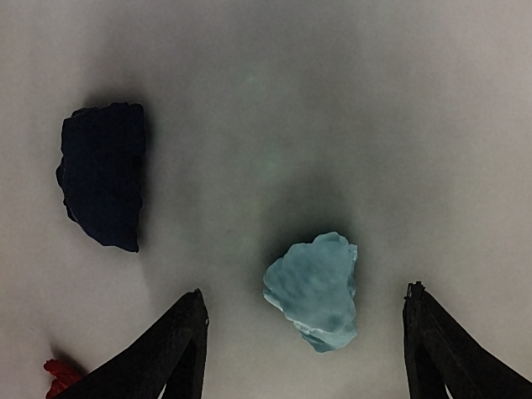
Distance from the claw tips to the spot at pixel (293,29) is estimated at 3.6 inches.
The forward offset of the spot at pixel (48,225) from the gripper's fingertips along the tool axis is 0.8 inches.
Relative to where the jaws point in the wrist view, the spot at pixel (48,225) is 0.5 inches up.
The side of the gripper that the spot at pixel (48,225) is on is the left.
